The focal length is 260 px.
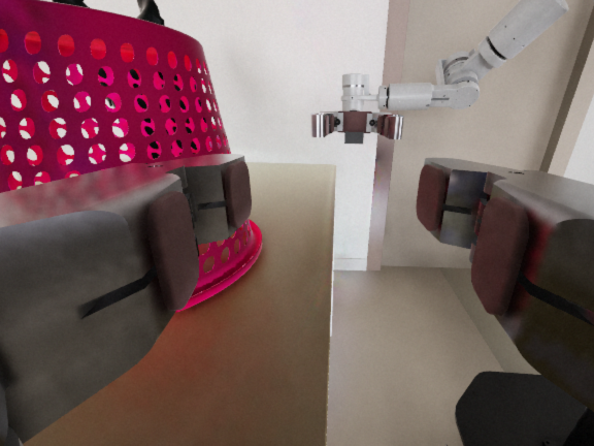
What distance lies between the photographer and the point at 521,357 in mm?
971

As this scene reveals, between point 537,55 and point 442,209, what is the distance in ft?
5.456

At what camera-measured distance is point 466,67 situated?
26.68 inches

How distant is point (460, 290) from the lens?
1380mm

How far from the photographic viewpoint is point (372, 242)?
5.059ft

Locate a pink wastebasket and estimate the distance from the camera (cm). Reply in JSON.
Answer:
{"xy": [47, 41], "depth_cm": 20.9}

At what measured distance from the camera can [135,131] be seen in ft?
0.787

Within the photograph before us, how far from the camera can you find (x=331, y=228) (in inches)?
17.47

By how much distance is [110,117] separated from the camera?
23.1cm

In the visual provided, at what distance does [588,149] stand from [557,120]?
0.220 meters

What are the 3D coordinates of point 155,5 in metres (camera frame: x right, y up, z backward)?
(-0.319, 0.507, -0.674)

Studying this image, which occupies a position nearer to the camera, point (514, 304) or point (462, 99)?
point (514, 304)

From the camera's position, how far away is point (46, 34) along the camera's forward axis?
0.683ft

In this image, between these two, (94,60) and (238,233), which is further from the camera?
(238,233)

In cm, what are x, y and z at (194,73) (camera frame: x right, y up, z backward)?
(-9.5, 14.5, -27.5)

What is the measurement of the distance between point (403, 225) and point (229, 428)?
5.033ft

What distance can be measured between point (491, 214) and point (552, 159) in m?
1.738

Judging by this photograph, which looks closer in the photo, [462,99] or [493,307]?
[493,307]
